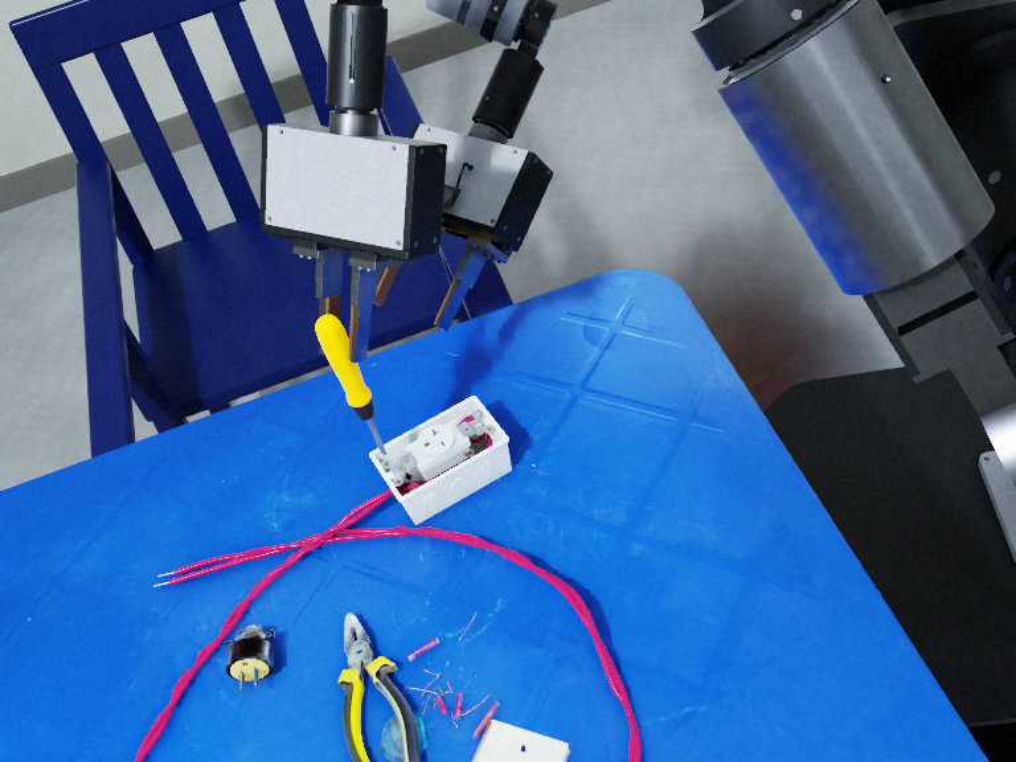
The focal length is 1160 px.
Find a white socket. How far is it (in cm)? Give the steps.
Position in the image: (434, 453)
Edge pixels: (393, 472), (485, 423)
Apparent span = sqrt((485 - 393)^2 + (472 - 423)^2) = 104 px
True span: about 9.4 cm
Distance from the camera = focal length * true span / apparent span = 1160 * 9.4 / 104 = 104.8 cm
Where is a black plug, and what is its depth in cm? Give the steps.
Position in the image: (244, 667)
Edge pixels: (248, 627), (253, 681)
Apparent span = sqrt((253 - 248)^2 + (681 - 627)^2) = 54 px
True span: about 4.4 cm
Distance from the camera = focal length * true span / apparent span = 1160 * 4.4 / 54 = 94.5 cm
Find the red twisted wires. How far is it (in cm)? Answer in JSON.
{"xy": [577, 601], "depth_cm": 92.6}
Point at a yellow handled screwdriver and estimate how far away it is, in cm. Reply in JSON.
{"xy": [331, 328], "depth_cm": 89.8}
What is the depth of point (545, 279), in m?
2.361
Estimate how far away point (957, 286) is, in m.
0.578
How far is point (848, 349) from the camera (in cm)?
207.3
